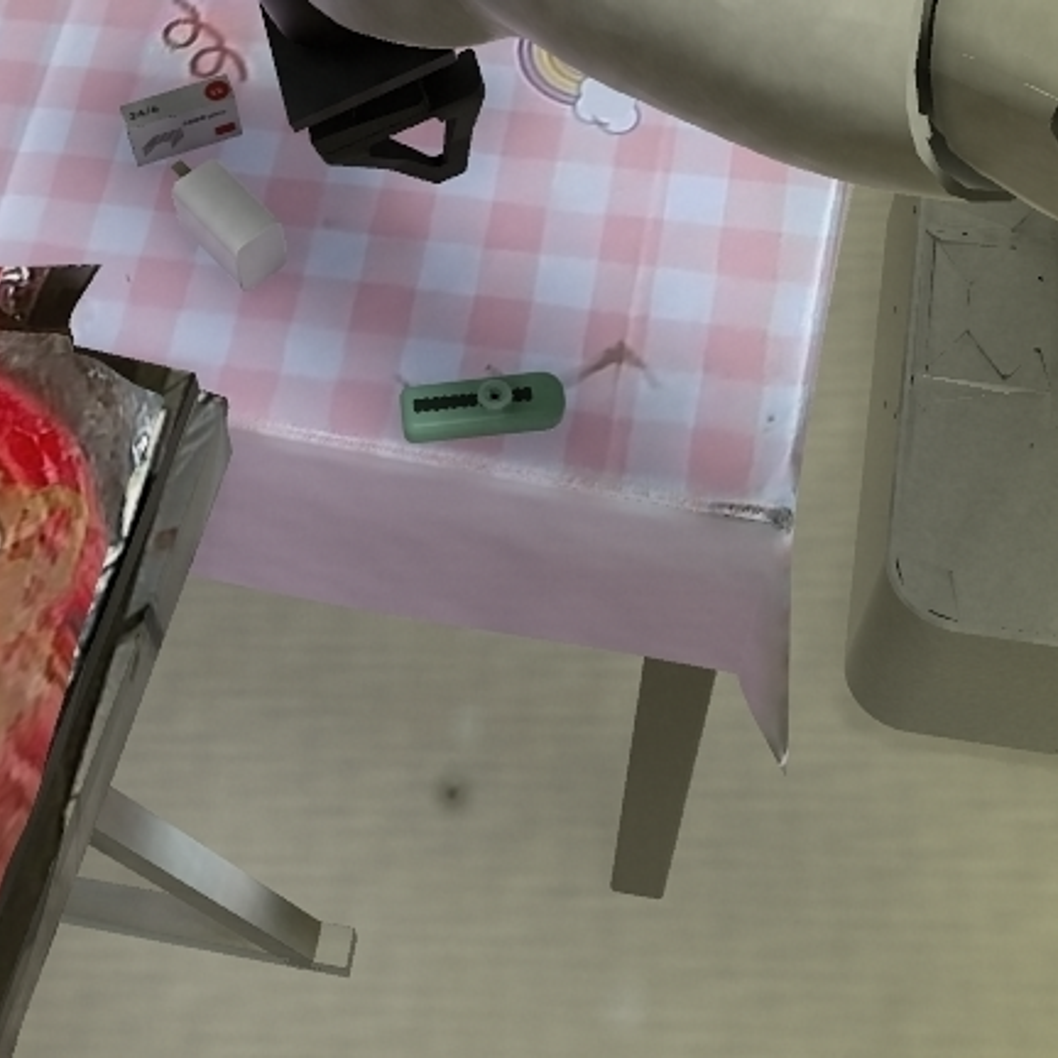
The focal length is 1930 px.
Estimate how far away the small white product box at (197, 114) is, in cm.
88.9
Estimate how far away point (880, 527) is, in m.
1.33
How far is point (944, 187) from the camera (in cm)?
40.4
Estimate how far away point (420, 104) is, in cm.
71.3
